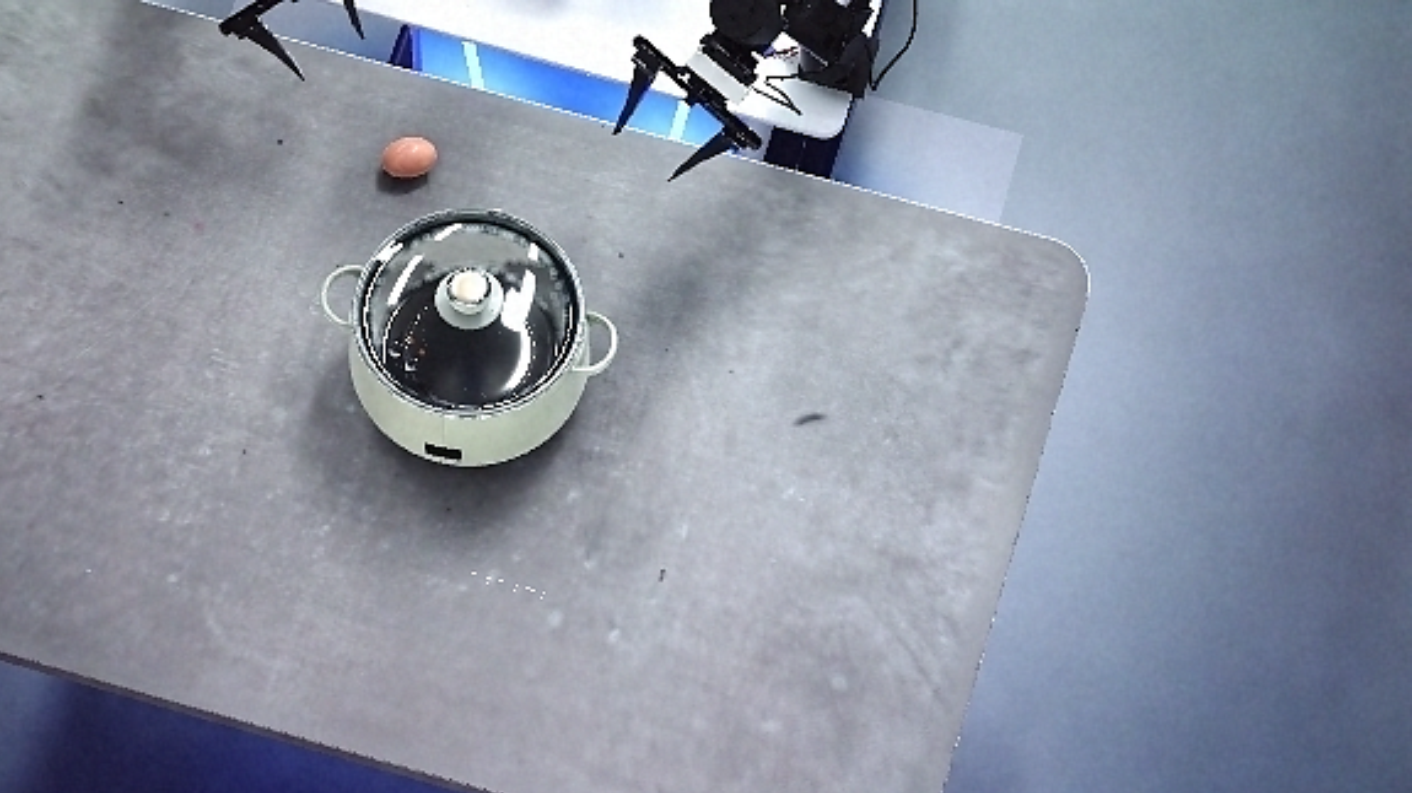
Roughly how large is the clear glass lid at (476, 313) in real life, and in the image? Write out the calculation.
Physical span ≈ 23.4 cm
Opposite edges: (354, 313), (584, 313)
Apparent span = 584 - 354 = 230 px
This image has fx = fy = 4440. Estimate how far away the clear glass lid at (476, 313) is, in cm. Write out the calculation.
Depth = focal length * physical span / apparent span = 4440 * 23.4 / 230 = 451.7 cm
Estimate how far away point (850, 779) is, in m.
4.46
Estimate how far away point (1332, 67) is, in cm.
569.1
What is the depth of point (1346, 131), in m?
5.65
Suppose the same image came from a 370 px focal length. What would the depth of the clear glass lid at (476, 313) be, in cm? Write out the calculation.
Depth = focal length * physical span / apparent span = 370 * 23.4 / 230 = 37.6 cm
